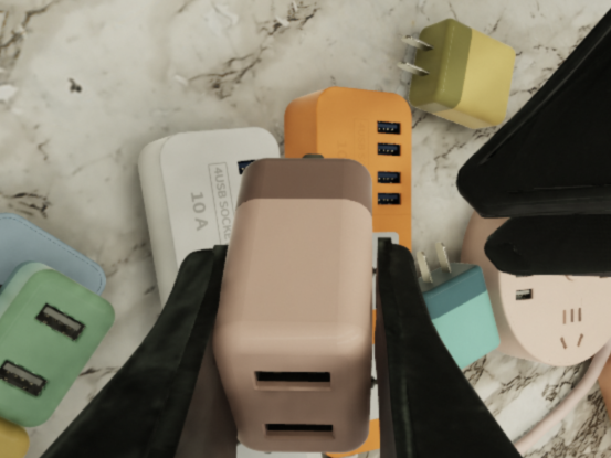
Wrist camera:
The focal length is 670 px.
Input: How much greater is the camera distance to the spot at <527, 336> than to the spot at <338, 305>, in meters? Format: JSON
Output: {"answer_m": 0.232}
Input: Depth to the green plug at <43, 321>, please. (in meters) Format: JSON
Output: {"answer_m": 0.193}
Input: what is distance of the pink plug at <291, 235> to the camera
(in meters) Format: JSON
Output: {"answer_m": 0.119}
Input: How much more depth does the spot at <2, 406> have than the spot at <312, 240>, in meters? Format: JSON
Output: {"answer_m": 0.067}
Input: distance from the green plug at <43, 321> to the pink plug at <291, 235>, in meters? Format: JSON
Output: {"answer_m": 0.105}
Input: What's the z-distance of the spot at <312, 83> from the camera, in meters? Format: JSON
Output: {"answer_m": 0.314}
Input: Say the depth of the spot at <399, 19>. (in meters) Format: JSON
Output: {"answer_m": 0.337}
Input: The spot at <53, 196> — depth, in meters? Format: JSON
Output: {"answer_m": 0.262}
